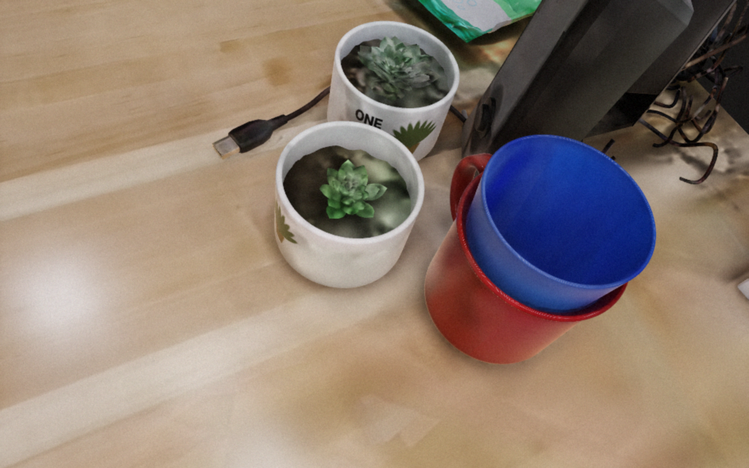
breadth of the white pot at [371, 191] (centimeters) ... 7.6
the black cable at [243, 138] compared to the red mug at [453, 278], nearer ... red mug
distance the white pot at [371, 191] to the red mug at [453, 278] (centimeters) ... 6.7
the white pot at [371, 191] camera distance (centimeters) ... 30.3
